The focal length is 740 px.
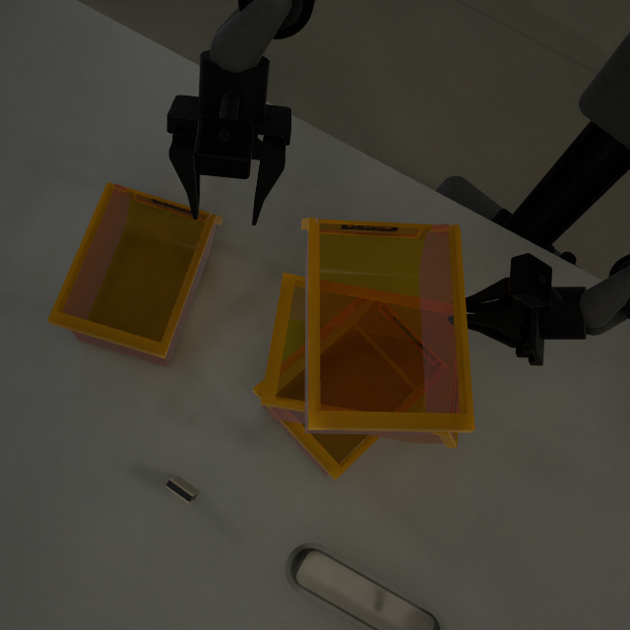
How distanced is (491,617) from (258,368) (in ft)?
1.491

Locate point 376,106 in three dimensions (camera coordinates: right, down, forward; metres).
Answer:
(0.176, -0.595, 2.102)

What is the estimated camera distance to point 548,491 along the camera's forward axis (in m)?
1.031

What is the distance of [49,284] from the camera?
3.412 ft

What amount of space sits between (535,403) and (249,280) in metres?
0.454

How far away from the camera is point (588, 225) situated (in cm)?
206.0

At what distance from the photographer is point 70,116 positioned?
3.700ft

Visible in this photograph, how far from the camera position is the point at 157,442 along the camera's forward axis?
98.9 centimetres

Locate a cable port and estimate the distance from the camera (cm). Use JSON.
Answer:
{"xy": [336, 581], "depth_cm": 95.9}

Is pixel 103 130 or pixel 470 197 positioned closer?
pixel 103 130

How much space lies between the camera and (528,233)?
4.982 feet

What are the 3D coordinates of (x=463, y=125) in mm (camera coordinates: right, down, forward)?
(426, -545, 2117)

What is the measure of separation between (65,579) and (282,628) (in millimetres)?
279

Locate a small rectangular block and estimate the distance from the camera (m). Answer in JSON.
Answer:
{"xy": [192, 493], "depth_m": 0.919}

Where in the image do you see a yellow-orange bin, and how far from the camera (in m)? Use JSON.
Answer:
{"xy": [383, 319], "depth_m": 0.811}

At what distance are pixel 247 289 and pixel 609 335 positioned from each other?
55.3 centimetres

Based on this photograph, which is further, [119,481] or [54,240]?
[54,240]

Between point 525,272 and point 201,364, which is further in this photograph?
point 201,364

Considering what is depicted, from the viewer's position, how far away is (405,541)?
98.6 centimetres

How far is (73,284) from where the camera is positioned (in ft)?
3.014
